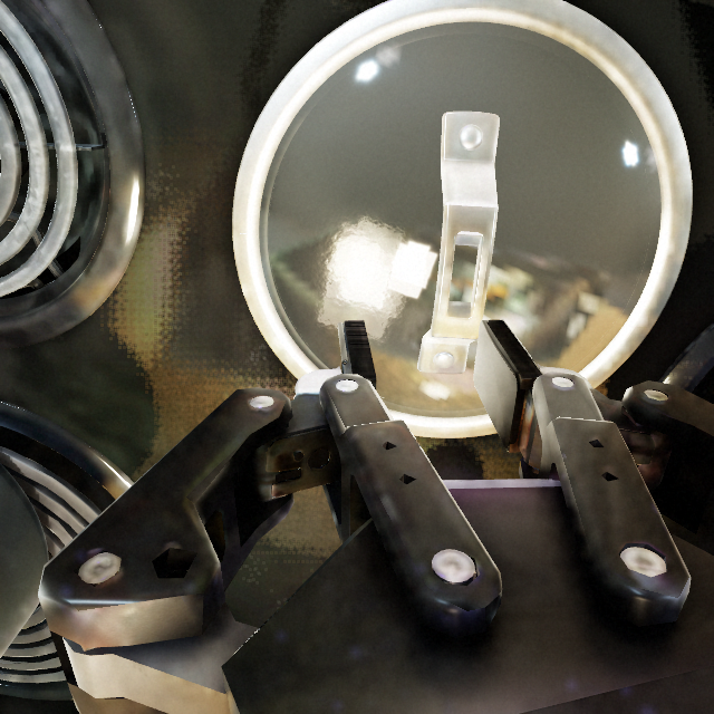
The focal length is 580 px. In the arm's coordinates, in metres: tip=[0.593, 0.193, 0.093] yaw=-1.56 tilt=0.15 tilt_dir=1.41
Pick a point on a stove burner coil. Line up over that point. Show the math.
Stove burner coil: at (25, 234)
Where the gripper would land: (418, 290)
Offset right in the image ≈ -0.162 m
Offset up in the image ≈ 0.014 m
Image right, in the arm's axes = (cos(yaw), sin(yaw)) = (cos(-1.56), sin(-1.56)) = (0.011, -1.000)
Image up, in the arm's axes = (-sin(yaw), cos(yaw)) = (1.000, 0.011)
Move = offset right × image right + offset up × image up = -0.162 × (0.011, -1.000) + 0.014 × (1.000, 0.011) = (0.012, 0.162) m
New position = tip + move = (0.593, 0.193) + (0.012, 0.162) = (0.605, 0.355) m
Distance to move = √(0.012² + 0.162²) = 0.162 m
Lined up before the move (within 0.02 m)? 0.162 ≥ 0.02, so no
